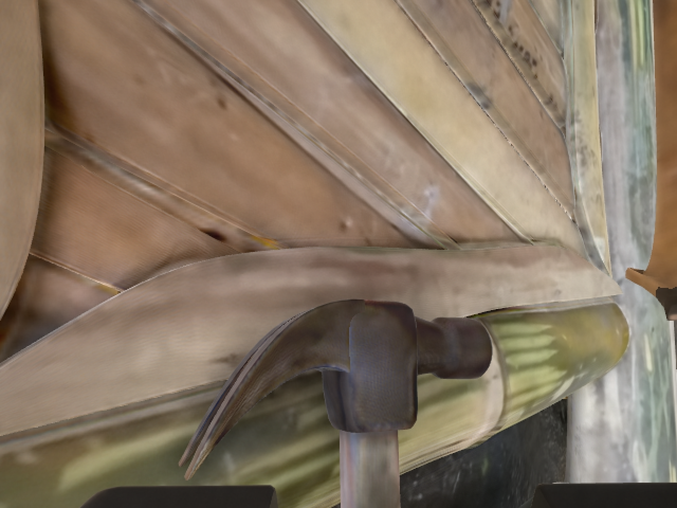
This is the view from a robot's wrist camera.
Q: How far is the surface at (529, 110) from me, looking through this camera (mm)? Just the number.
A: 285
Q: Tell me if the surface at (78, 475) is farther away than the surface at (157, 170). (yes/no)
A: no
Q: If I drew a straight line from the surface at (310, 260) to the surface at (423, 351), how long would it be (mm)? Just the number.
A: 52
Q: How far off is the surface at (302, 406) from whoever took this picture (mm)? Just the number.
A: 168
